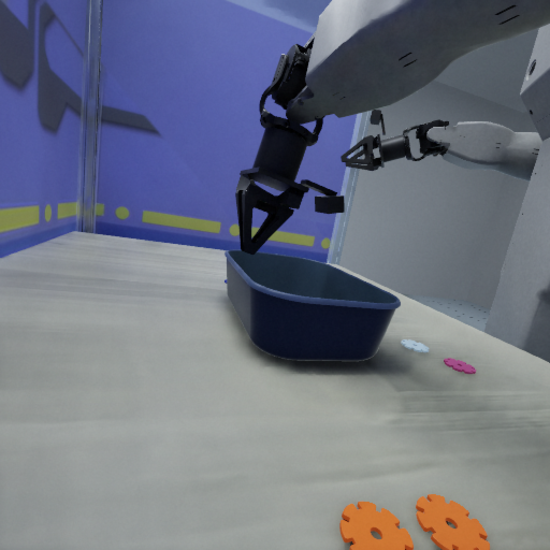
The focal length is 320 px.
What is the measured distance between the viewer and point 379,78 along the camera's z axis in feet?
1.030

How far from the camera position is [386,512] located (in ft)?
0.523

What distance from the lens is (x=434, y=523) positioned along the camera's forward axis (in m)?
0.158

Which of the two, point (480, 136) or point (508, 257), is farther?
point (480, 136)

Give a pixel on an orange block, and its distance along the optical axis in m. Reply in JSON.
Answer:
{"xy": [462, 540], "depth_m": 0.152}

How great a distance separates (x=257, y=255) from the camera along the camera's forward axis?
508mm

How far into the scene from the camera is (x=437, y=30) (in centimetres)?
26.1

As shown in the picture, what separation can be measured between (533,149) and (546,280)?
1.254ft

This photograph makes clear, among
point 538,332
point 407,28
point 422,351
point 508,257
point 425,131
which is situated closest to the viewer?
point 407,28

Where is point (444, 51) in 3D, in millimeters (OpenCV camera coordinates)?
(145, -192, 277)

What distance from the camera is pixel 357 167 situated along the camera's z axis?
91.9 centimetres

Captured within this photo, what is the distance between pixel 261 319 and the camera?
0.302m

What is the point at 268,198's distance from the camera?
0.398m

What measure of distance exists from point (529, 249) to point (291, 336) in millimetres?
520

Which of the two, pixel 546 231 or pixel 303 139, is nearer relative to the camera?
pixel 303 139

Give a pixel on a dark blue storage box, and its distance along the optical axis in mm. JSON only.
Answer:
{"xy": [280, 312], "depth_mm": 289}

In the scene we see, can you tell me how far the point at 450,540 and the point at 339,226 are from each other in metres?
0.956

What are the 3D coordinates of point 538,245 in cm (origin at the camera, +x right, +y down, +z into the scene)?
(43.9, -4.9, 53.9)

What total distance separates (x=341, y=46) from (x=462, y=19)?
96 mm
